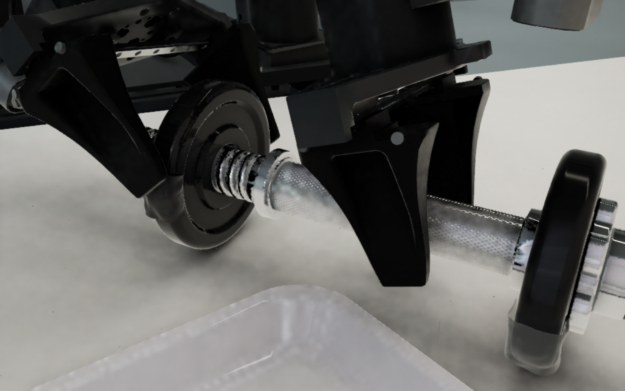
The nearer to the camera, of the surface at [10, 162] and the black plate at pixel [570, 222], is the black plate at pixel [570, 222].
A straight line from the surface at [97, 277] to the surface at [100, 356] would be 6 cm long.
The estimated distance from the surface at [29, 134] to the surface at [57, 368] is 29 cm.
The surface at [100, 356] has a depth from the camera of 28 cm.
Looking at the surface at [472, 211] and the surface at [97, 277], the camera sits closer to the surface at [472, 211].
Comparing the surface at [29, 134] and the surface at [568, 57], the smaller distance from the camera belongs to the surface at [29, 134].
The range from the camera to the surface at [57, 368] is 27 cm.
